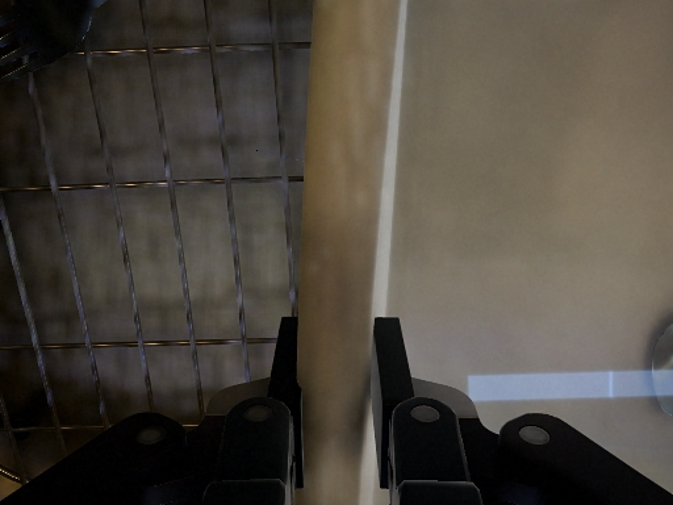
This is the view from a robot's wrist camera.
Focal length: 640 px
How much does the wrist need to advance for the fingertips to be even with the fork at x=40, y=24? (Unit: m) 0.141 m
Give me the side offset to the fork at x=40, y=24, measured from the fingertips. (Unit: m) left by 0.125 m
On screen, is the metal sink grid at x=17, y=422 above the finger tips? no
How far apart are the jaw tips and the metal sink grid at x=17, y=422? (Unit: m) 0.270 m
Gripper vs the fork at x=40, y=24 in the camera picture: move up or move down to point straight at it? up
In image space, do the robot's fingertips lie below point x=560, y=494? no
